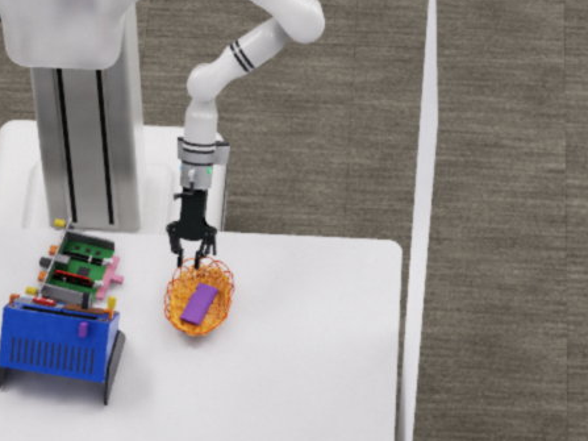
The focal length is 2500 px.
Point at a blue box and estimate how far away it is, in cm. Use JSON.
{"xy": [26, 335], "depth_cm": 440.6}
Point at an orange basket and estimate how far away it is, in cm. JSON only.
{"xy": [178, 298], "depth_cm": 457.8}
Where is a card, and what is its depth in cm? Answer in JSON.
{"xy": [88, 258], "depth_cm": 463.1}
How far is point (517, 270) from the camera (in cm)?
556.0
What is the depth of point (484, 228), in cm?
563.0
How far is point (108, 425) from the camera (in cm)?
442.9
